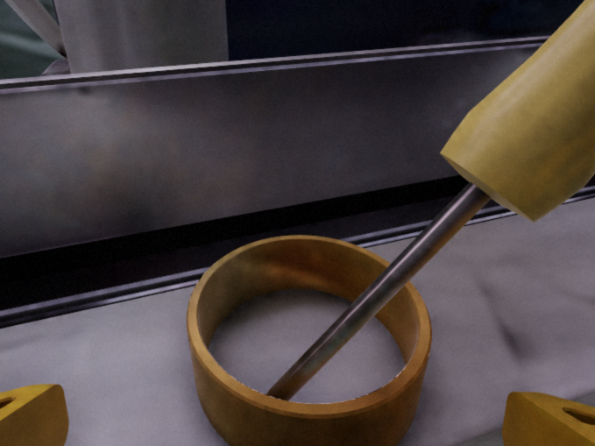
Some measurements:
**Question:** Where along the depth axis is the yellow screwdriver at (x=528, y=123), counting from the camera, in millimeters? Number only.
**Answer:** 68

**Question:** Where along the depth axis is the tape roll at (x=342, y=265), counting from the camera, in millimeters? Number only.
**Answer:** 146

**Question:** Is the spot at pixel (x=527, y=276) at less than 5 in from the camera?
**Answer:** Nope.

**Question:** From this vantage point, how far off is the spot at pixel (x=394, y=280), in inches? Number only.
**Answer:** 3

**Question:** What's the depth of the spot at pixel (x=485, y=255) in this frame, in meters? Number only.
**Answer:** 0.18

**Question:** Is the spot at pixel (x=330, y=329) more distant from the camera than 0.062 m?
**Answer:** Yep.

